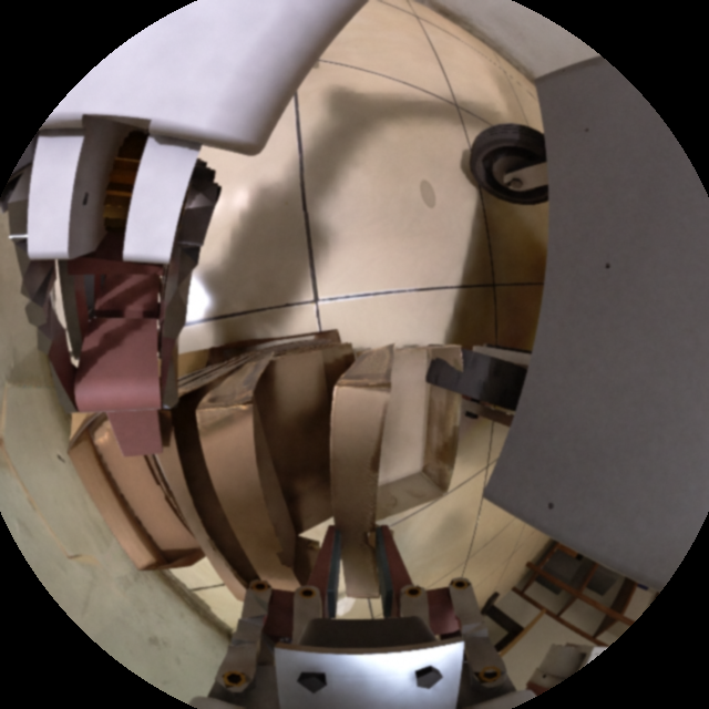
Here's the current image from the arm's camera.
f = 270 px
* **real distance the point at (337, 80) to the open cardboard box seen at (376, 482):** 20 in
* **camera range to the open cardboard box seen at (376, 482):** 5 in
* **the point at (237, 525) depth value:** 4 in
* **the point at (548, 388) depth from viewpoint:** 6 in
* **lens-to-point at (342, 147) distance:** 11 in
